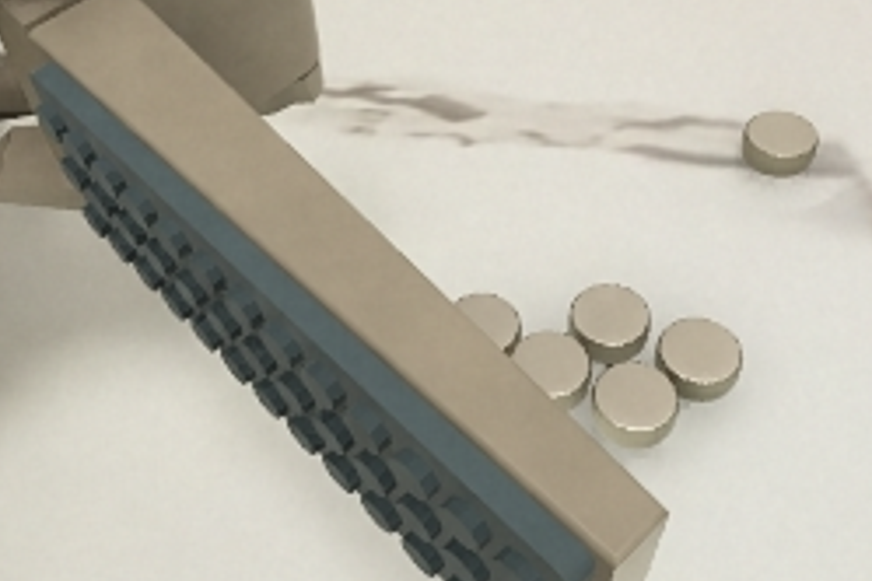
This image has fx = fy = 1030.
1. For the silver button battery at (x=632, y=414), is its width over 1 inch?
No
